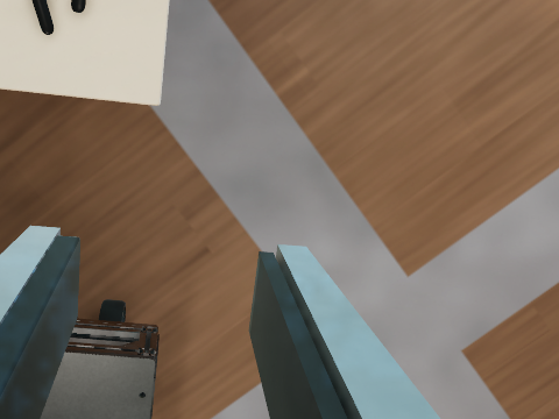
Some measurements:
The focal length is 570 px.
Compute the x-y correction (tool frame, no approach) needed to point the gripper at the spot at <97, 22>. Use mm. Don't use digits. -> Left sixty-one millimetres, up forty-seven millimetres
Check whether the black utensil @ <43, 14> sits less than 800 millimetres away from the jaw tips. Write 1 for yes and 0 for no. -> 1
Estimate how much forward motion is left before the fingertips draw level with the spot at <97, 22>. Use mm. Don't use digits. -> Three hundred eighty-nine millimetres
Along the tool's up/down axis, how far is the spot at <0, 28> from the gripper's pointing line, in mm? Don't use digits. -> Up forty-three millimetres
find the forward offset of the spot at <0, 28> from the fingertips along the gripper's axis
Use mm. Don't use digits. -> Three hundred eighty-nine millimetres
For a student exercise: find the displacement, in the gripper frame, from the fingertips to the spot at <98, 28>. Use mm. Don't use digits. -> Left sixty millimetres, up forty-three millimetres, forward three hundred eighty-nine millimetres
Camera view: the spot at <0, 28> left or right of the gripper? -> Left
